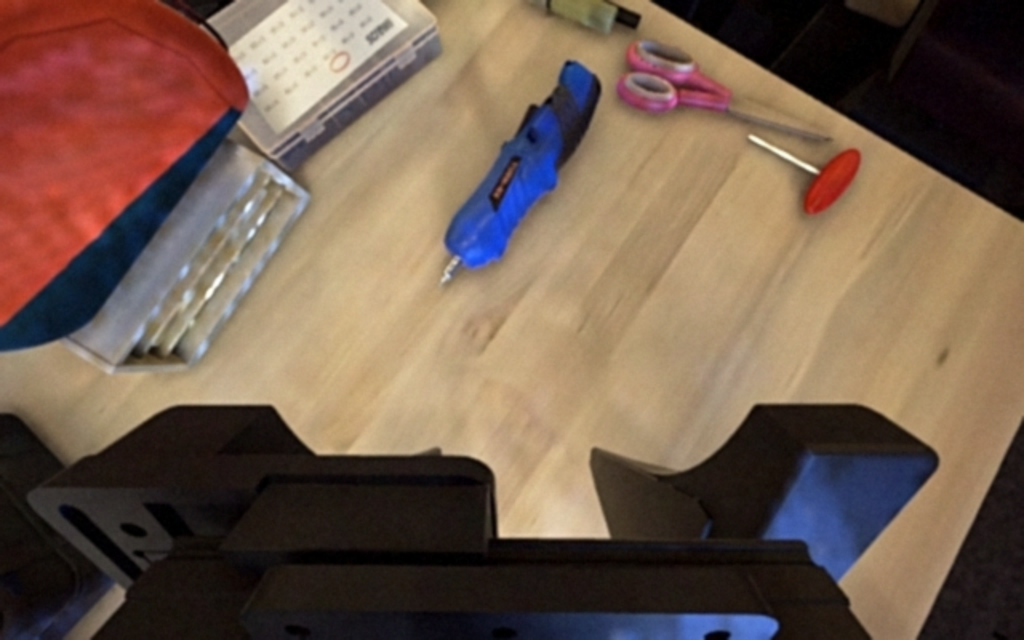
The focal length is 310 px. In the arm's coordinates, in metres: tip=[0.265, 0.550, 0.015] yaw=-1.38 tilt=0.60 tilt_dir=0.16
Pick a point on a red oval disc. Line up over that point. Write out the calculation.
Red oval disc: at (828, 194)
Going straight down, the gripper lands at: (514, 417)
Error right in the image ≈ 0.278 m
Error up in the image ≈ 0.192 m
Image right, in the arm's axes = (cos(yaw), sin(yaw)) = (cos(-1.38), sin(-1.38)) = (0.190, -0.982)
Image up, in the arm's axes = (-sin(yaw), cos(yaw)) = (0.982, 0.190)
Move = error right × image right + error up × image up = 0.278 × (0.190, -0.982) + 0.192 × (0.982, 0.190) = (0.241, -0.237) m
Target = tip + move = (0.265, 0.550) + (0.241, -0.237) = (0.506, 0.313) m
Length of the move = √(0.241² + (-0.237)²) = 0.338 m
Lined up before moving (within 0.02 m)? 0.338 ≥ 0.02, so no
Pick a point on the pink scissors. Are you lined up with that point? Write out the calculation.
Pink scissors: at (647, 64)
Going straight down, the gripper lands at: (514, 417)
Error right in the image ≈ 0.129 m
Error up in the image ≈ 0.326 m
Image right, in the arm's axes = (cos(yaw), sin(yaw)) = (cos(-1.38), sin(-1.38)) = (0.190, -0.982)
Image up, in the arm's axes = (-sin(yaw), cos(yaw)) = (0.982, 0.190)
Move = error right × image right + error up × image up = 0.129 × (0.190, -0.982) + 0.326 × (0.982, 0.190) = (0.345, -0.065) m
Target = tip + move = (0.265, 0.550) + (0.345, -0.065) = (0.610, 0.485) m
Length of the move = √(0.345² + (-0.065)²) = 0.351 m
Lined up (within 0.02 m)? 0.351 ≥ 0.02, so no
